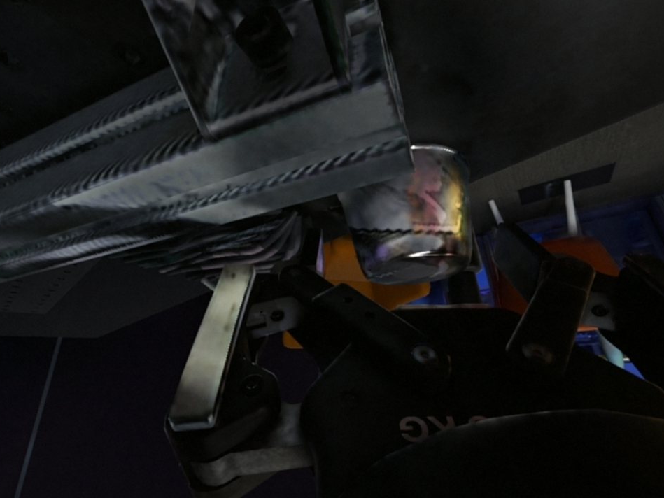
How far are the pincers' tips from the surface at (x=132, y=286) (meters)? Number only.
Answer: 0.337
From the end effector's own viewpoint, up or down to point at the surface at (x=119, y=282)?
Answer: down
Does pointing the jaws straight at the surface at (x=464, y=190) require an upward or a downward shift in the gripper camera image?
Answer: up
Can you confirm the surface at (x=464, y=190) lies to the right of the end effector?
Answer: Yep
how far forward along the tool axis is the surface at (x=464, y=190) relative to the finger tips
Use meters. Number only.
Answer: 0.005
Measure the sideways offset of the surface at (x=119, y=282) from the jaws. Use meters. Number only. Count right as positive.
Answer: -0.276
Distance from the jaw tips to the surface at (x=119, y=282) along the approach axis (meters)? Number only.
Answer: 0.127
